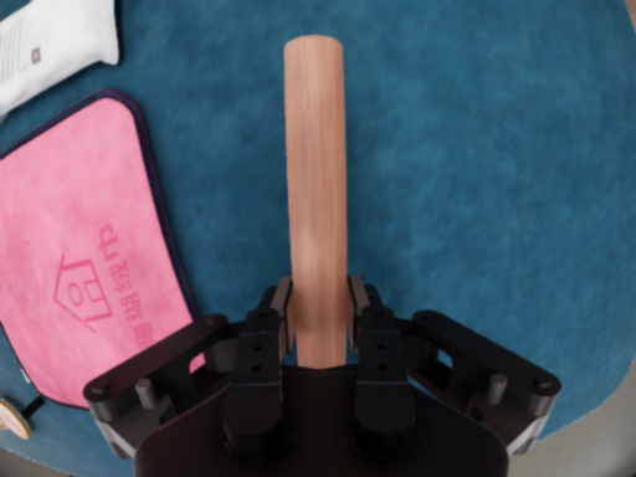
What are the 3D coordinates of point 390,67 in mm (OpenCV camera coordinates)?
(46, -109, 179)

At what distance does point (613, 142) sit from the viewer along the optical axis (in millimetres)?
184

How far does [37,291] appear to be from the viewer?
21.8 cm

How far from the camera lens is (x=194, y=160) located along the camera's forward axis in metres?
0.20

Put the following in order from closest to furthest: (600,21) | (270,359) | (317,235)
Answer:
1. (270,359)
2. (317,235)
3. (600,21)

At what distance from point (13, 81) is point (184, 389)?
0.899 feet

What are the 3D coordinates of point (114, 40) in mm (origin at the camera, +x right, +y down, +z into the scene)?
(-144, -140, 162)

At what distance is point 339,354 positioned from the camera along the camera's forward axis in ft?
0.48

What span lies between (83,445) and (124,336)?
26.5 centimetres

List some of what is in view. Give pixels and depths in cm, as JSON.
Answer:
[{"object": "brown wooden stick", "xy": [307, 123], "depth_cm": 11.6}]

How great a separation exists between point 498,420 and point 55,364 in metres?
0.38

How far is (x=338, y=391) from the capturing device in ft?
0.24

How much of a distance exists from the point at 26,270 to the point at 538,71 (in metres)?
0.47

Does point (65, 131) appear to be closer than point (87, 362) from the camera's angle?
Yes

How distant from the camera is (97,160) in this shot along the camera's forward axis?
18.9 cm

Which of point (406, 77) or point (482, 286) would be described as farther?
point (482, 286)

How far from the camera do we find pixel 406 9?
16.8cm

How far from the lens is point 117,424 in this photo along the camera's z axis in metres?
0.06
